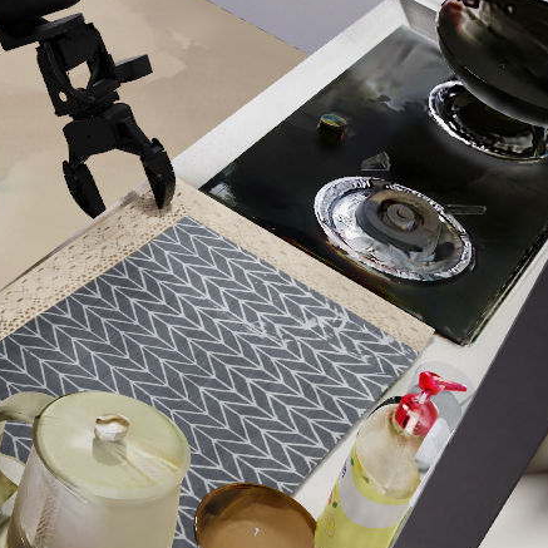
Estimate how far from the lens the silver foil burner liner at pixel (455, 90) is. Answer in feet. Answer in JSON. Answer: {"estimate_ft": 7.4}
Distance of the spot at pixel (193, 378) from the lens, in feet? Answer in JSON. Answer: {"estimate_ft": 5.1}
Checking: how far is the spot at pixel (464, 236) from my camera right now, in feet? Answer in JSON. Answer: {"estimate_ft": 6.3}
